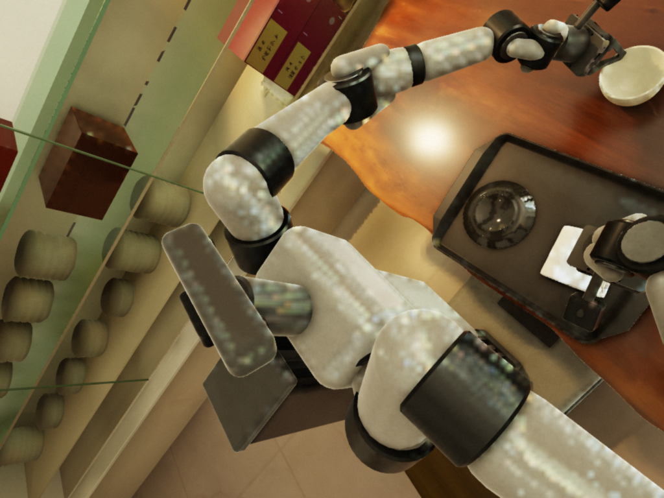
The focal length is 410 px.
lens-to-spot at (269, 228) distance: 0.538 m
lens-to-black saucer at (489, 223) distance: 0.886 m
lens-to-spot at (499, 462) distance: 0.278 m
lens-to-spot at (564, 390) distance: 1.168 m
lens-to-spot at (447, 144) distance: 1.010 m
lens-to-spot at (559, 292) distance: 0.797 m
depth difference (the spot at (395, 139) farther than the spot at (626, 115)): 0.324 m
range the spot at (269, 228) to the black saucer at (489, 223): 0.552 m
